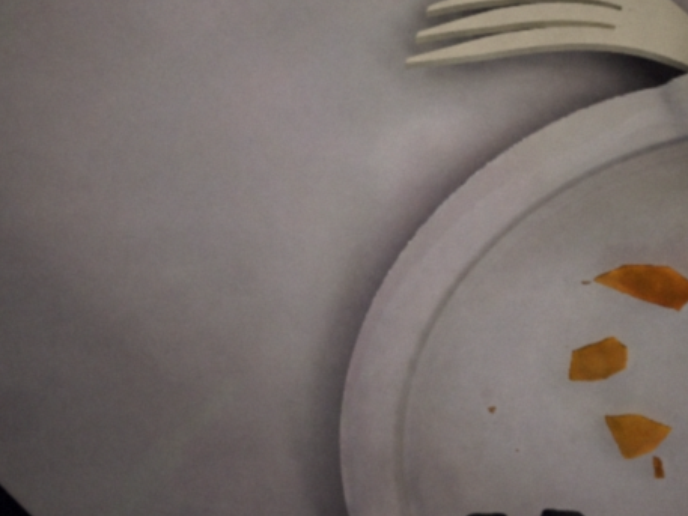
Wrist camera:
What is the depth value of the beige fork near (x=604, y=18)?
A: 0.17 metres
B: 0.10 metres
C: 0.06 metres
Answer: A
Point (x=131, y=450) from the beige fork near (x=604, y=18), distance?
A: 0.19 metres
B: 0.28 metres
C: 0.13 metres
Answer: C
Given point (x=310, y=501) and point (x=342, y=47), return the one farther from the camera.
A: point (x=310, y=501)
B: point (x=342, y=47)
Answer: A
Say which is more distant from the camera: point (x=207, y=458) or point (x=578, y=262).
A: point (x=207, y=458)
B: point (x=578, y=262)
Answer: A
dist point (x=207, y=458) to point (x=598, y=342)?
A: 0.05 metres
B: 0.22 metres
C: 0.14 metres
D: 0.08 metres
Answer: D
